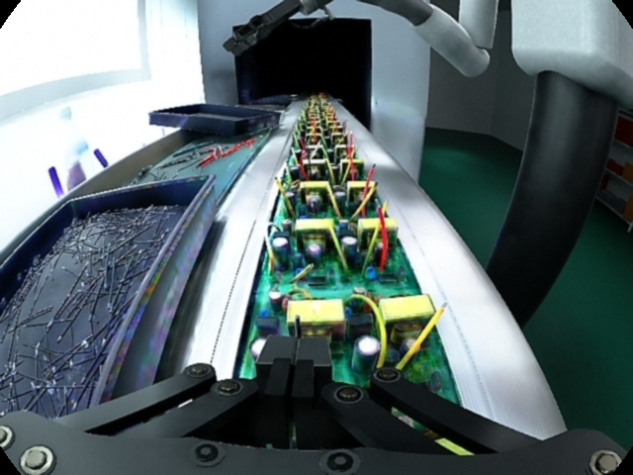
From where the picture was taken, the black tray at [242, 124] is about 39.3 cm away.
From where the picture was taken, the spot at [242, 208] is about 21.8 cm away.
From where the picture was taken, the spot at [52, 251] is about 13.9 cm away.
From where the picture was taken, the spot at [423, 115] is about 104.2 cm away.
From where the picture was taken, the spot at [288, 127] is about 53.3 cm away.
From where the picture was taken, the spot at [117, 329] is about 8.7 cm away.
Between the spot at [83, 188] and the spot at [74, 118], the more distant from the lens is the spot at [74, 118].
